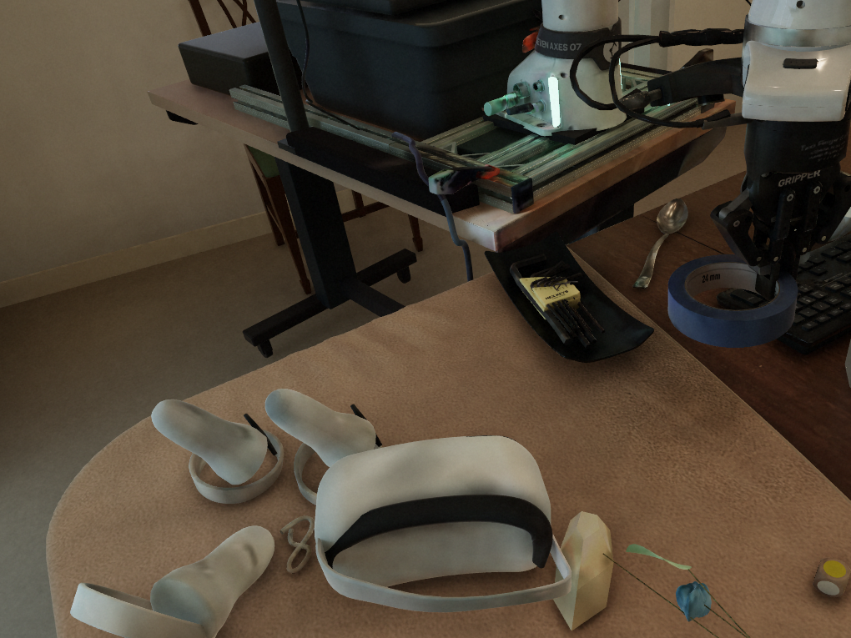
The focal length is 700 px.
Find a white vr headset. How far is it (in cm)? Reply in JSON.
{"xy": [496, 485], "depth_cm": 49.9}
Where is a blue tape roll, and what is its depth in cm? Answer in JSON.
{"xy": [730, 325], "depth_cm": 58.0}
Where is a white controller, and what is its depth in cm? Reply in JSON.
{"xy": [317, 436], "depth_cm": 57.1}
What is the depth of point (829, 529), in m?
0.549
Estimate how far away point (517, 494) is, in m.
0.493
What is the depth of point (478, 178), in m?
0.976
